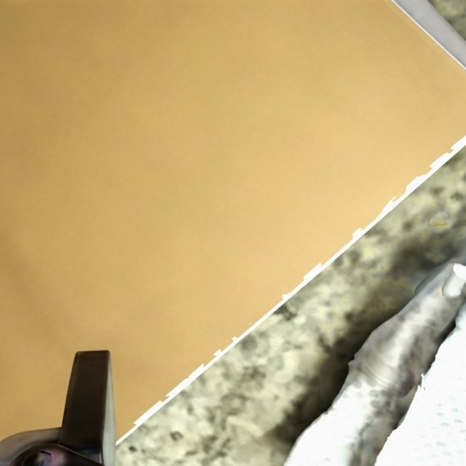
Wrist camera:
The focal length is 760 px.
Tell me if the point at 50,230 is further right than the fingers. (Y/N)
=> N.
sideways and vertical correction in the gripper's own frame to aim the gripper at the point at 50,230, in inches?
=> left by 3.0, then down by 0.4
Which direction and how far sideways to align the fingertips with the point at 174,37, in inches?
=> left by 1.1
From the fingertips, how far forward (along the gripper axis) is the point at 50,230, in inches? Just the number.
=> 5.5
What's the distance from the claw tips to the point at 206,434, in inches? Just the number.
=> 9.2
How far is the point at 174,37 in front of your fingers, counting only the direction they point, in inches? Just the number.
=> 4.4
